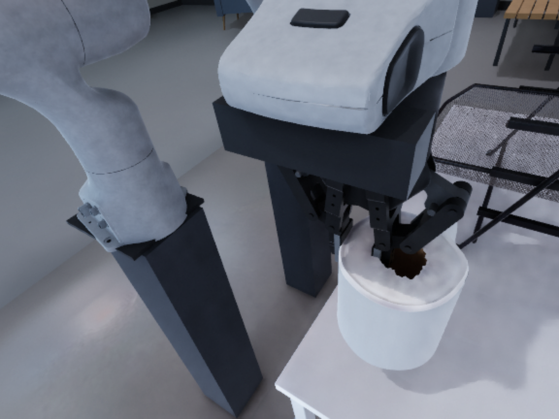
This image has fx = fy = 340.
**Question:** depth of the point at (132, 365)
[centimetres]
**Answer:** 125.5cm

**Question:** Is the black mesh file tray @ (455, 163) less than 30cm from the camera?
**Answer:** no

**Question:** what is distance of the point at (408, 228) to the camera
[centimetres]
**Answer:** 24.3cm

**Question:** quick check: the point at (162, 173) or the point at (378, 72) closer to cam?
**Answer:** the point at (378, 72)

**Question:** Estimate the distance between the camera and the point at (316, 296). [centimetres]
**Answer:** 137.1cm

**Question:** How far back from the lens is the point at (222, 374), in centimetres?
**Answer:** 91.8cm

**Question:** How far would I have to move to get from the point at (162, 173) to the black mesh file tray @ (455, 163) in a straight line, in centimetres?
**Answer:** 45.5cm

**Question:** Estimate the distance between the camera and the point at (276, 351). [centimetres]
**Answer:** 121.9cm

